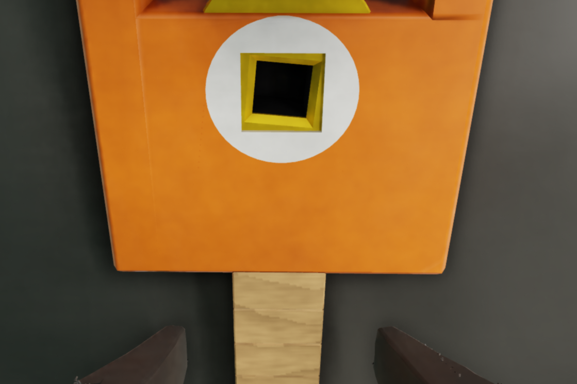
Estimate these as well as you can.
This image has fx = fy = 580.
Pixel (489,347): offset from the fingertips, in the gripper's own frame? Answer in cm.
5.1 cm to the right / 1.5 cm down / 1.3 cm forward
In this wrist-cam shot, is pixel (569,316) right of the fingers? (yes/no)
Yes
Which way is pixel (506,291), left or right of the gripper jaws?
Right
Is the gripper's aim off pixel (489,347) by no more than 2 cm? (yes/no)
No
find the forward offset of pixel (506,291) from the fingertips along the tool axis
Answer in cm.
1.3 cm
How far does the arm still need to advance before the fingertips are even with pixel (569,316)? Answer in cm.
1.3 cm
